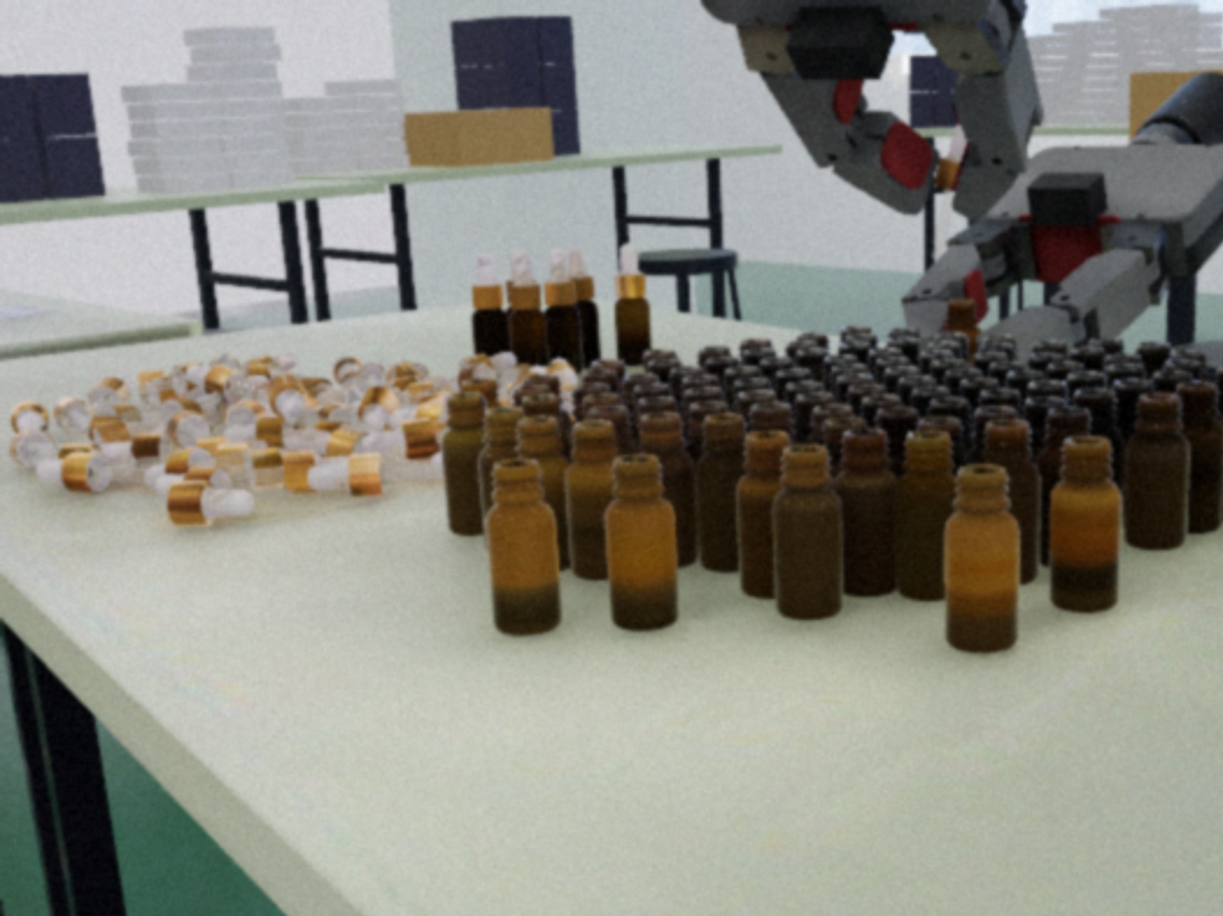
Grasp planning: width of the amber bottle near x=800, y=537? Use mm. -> 23
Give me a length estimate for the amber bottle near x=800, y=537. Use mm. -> 60
